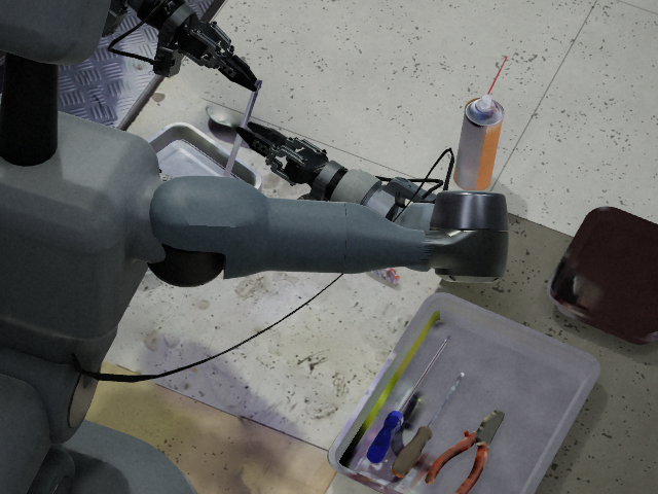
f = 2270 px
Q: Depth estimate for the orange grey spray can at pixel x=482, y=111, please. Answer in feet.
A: 12.2
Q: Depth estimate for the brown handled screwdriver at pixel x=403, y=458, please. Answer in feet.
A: 11.2
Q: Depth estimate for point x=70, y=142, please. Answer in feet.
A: 9.0
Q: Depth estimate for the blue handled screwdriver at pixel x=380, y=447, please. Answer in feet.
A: 11.3
